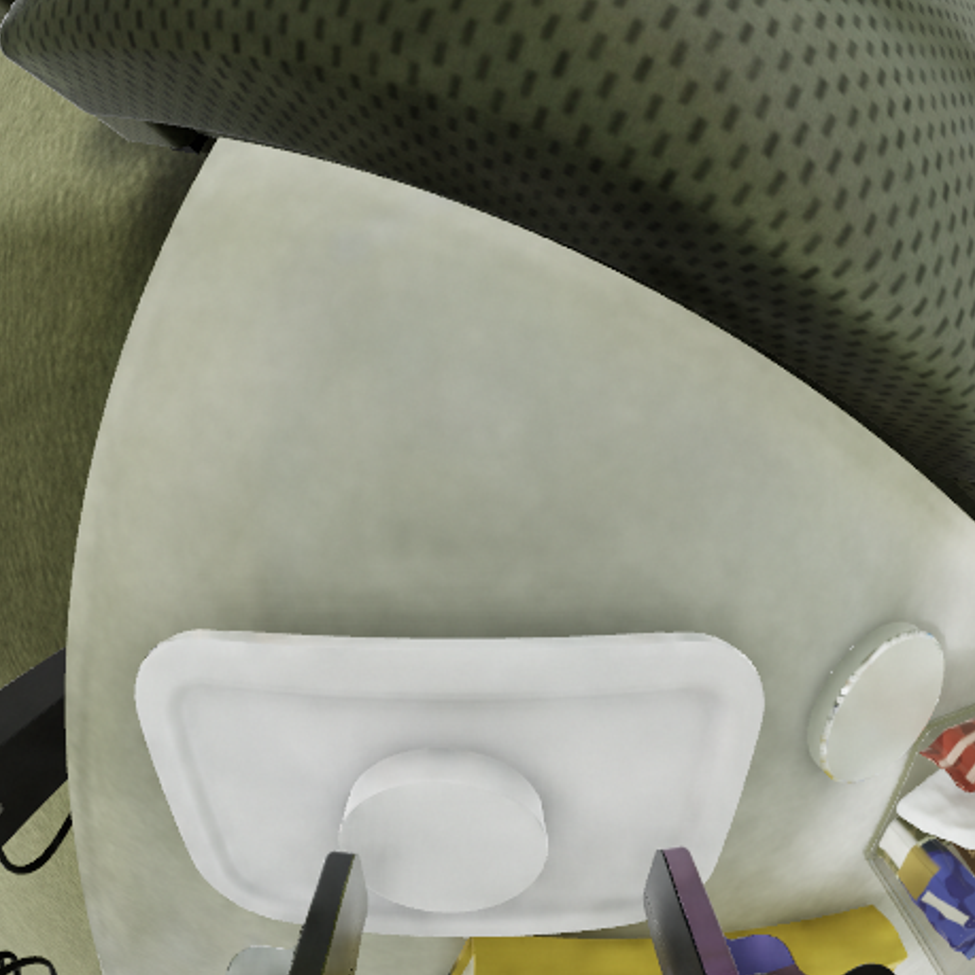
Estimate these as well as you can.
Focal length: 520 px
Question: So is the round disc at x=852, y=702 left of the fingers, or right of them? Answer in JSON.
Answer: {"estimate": "right"}

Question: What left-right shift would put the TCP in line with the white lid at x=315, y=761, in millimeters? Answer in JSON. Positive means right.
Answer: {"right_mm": -47}

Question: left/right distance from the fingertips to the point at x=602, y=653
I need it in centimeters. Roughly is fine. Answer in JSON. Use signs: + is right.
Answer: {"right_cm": 2}

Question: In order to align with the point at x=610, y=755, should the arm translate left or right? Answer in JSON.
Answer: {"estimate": "right"}

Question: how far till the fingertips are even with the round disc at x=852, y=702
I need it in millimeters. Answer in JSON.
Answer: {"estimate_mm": 38}

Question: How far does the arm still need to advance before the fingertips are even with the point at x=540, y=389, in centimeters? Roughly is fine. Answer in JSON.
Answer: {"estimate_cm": 5}

